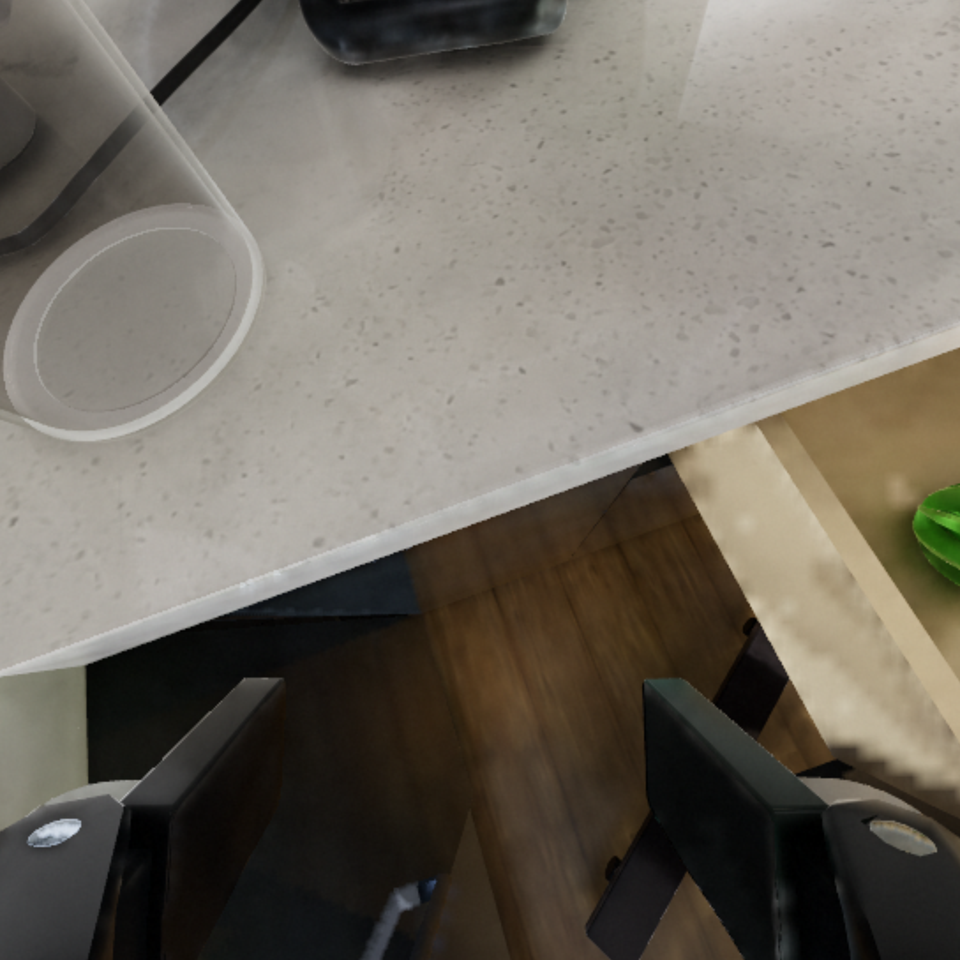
In the plane normal to the approach direction, the tool must move to align with the black power cord located at (193, 60) by 4.9 inches to the left and 9.5 inches up.
Relative to the gripper, the point at (313, 929) is on the left.
For the jaws to point directly at the point at (313, 929), the camera frame direction is down.
The axial distance from the jaws to the black power cord located at (193, 60) is 4.3 inches.
The gripper's remaining advance to be level with the point at (313, 929) is 8.7 inches.
